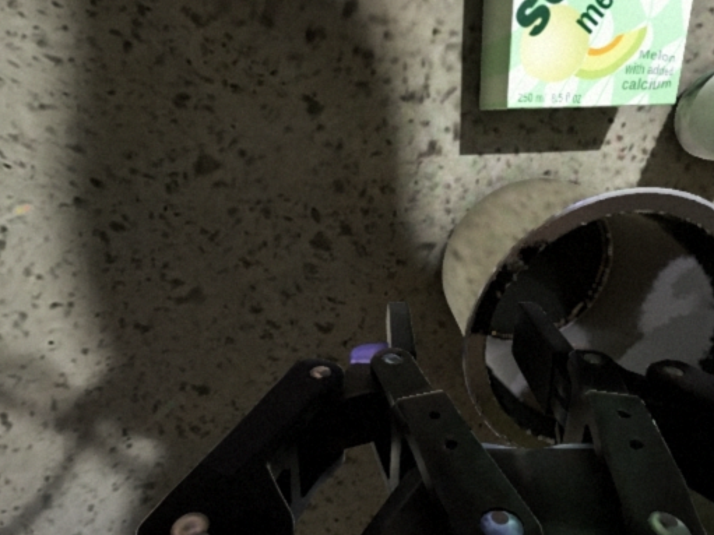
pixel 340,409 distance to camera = 11.5 centimetres
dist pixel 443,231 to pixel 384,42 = 8.6 centimetres
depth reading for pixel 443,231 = 21.8 centimetres
